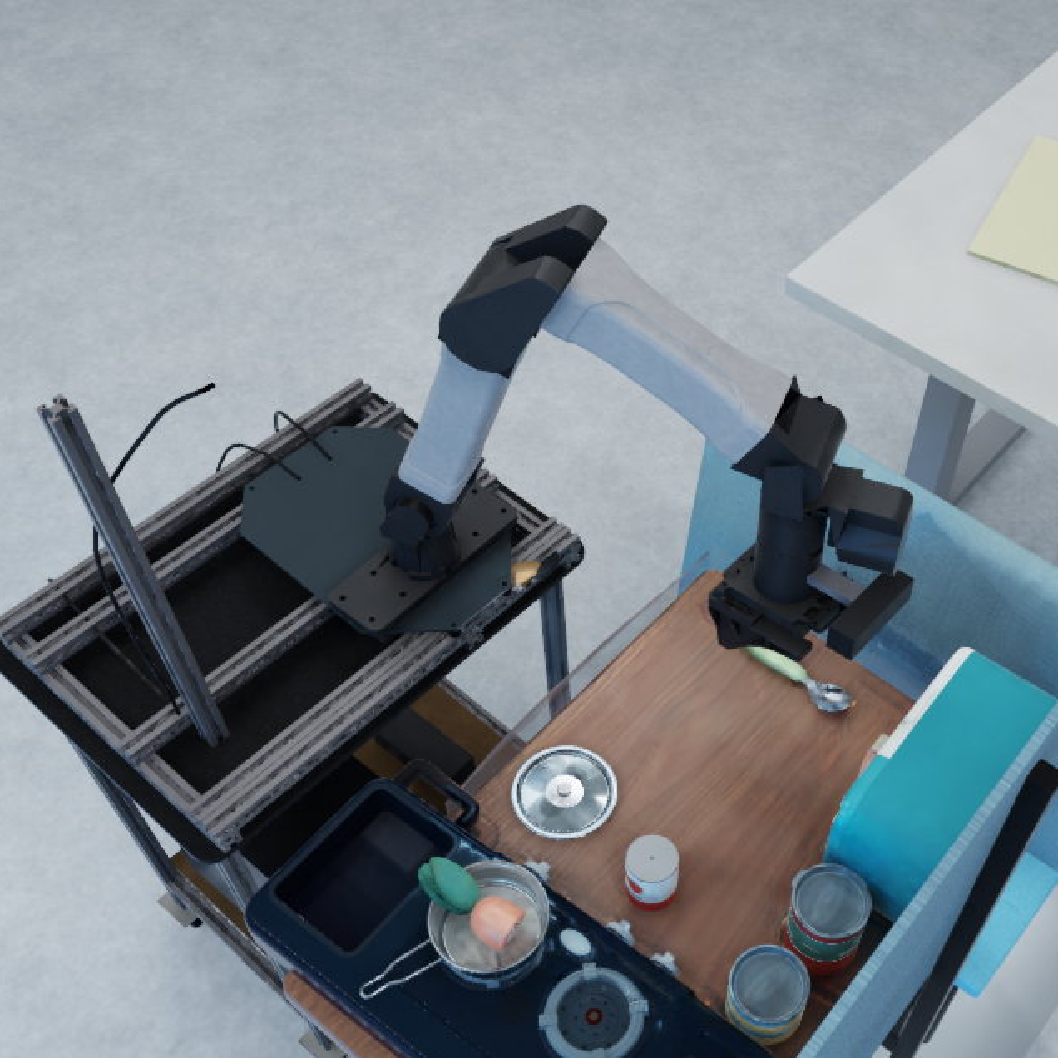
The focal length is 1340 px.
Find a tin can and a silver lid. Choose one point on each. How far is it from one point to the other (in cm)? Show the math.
Tin can: at (782, 988), depth ≈ 109.1 cm
Silver lid: at (574, 791), depth ≈ 123.7 cm
Difference across the image ≈ 23.6 cm
Depth difference = 123.7 - 109.1 = 14.6 cm
Straight-line distance = sqrt(difference across the image^2 + depth difference^2) = sqrt(23.6^2 + 14.6^2) = 27.8 cm
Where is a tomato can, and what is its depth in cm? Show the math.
Position in the image: (812, 924)
Edges: (788, 912), (864, 926)
Apparent size = sqrt((864 - 788)^2 + (926 - 912)^2) = 77 px
True size ≈ 6.4 cm
Distance from the camera = focal length * true size / apparent size = 1340 * 6.4 / 77 = 111.4 cm
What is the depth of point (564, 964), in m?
1.102
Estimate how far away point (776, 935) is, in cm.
117.0
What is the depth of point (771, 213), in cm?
285.0
